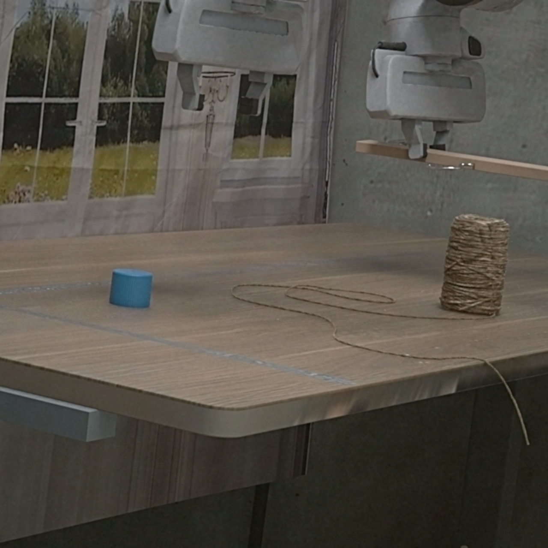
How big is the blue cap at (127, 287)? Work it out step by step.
True size ≈ 4.1 cm
Edge pixels: (110, 286), (151, 290)
Size in pixels = √((151 - 110)² + (290 - 286)²) = 41 px
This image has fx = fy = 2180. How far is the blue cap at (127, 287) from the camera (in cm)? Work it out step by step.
Depth = focal length × true size / size in pixels = 2180 × 4.1 / 41 = 218.0 cm
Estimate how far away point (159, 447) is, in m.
3.010
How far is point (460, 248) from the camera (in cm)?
243.5
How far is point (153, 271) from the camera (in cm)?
250.1
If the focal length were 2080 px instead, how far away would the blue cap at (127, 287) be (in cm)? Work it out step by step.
Depth = focal length × true size / size in pixels = 2080 × 4.1 / 41 = 208.0 cm
